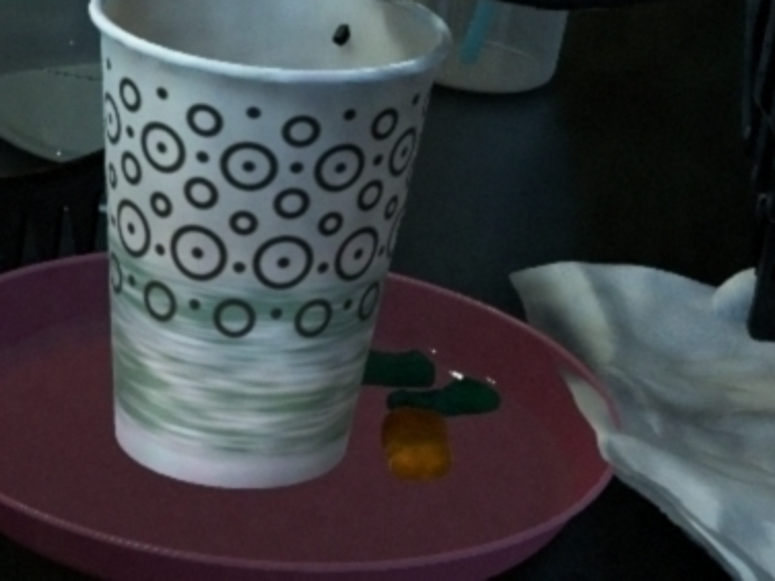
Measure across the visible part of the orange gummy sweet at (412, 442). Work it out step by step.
True size ≈ 1.8 cm
Edges: (381, 442), (449, 442)
Size in the image = 449 - 381 = 68 px
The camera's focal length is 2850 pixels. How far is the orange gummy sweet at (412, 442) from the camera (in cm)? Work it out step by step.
Distance from the camera = focal length * true size / size in the image = 2850 * 1.8 / 68 = 75.4 cm
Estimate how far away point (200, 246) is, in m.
0.680
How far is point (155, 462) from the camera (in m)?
0.709
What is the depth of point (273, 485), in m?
0.708
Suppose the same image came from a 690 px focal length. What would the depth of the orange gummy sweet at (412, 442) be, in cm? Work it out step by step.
Distance from the camera = focal length * true size / size in the image = 690 * 1.8 / 68 = 18.3 cm
